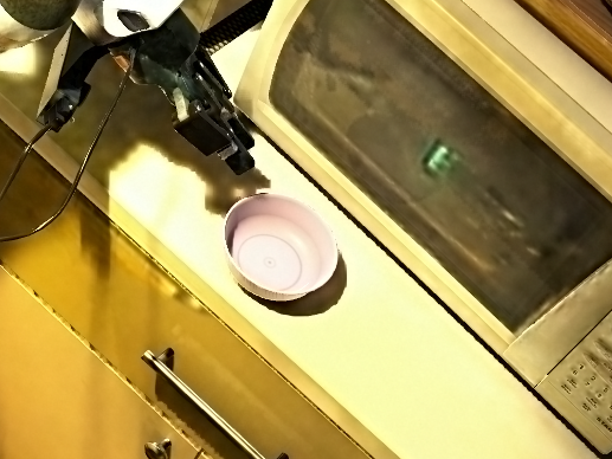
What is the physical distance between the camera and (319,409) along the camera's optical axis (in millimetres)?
1253

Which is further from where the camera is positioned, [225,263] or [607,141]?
[225,263]

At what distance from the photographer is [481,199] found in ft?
3.89

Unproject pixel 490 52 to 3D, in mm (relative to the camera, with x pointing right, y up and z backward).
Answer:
(157, 150, -1103)

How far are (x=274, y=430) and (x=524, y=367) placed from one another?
0.854 ft

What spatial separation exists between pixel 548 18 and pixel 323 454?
477mm

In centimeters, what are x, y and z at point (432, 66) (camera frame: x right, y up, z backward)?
(11.2, 14.4, -114.8)

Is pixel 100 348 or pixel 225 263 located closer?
pixel 225 263

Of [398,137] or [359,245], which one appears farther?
[359,245]

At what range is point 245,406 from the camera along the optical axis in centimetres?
132.8

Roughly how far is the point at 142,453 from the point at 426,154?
0.55 m

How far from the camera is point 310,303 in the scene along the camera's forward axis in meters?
1.27

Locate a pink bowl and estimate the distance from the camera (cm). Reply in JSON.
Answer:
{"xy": [292, 258], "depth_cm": 128.9}

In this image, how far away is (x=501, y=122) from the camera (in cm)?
113.0

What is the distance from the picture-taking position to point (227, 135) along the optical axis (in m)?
1.18

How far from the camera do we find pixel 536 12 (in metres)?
1.14

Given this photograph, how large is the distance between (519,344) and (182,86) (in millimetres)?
402

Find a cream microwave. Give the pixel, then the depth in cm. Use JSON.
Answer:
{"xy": [569, 169], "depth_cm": 110.8}

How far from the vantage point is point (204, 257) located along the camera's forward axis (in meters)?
1.26
